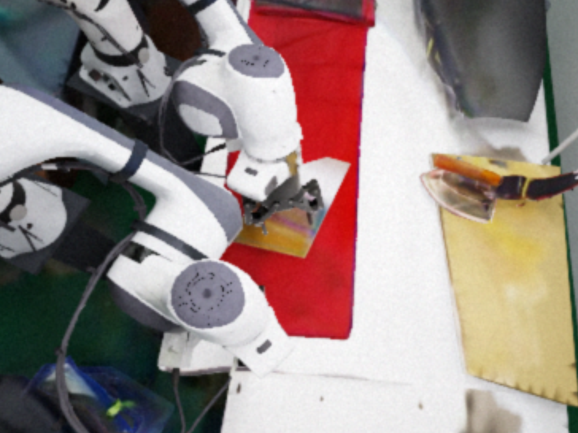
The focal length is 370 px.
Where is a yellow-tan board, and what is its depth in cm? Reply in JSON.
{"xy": [526, 295], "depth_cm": 86.0}
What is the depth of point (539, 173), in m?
0.958
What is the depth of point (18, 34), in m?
1.369
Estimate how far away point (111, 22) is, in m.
0.753
